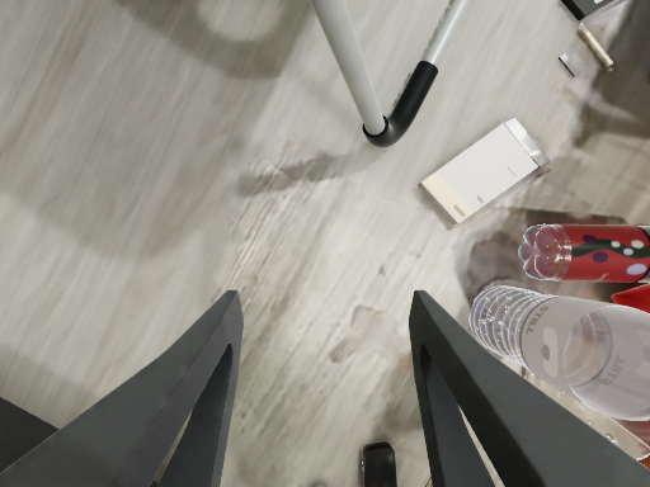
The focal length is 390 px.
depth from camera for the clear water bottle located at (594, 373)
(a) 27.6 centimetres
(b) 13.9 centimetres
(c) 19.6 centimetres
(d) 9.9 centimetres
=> (c) 19.6 centimetres
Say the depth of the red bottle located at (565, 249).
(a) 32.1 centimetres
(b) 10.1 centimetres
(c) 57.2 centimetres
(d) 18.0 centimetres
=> (a) 32.1 centimetres
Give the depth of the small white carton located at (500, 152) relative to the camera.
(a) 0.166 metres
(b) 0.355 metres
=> (b) 0.355 metres
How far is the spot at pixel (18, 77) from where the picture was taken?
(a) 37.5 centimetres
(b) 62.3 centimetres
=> (a) 37.5 centimetres
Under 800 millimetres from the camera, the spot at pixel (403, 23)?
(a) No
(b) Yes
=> (b) Yes
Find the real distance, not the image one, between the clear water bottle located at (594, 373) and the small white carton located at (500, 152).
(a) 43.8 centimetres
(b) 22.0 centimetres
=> (b) 22.0 centimetres
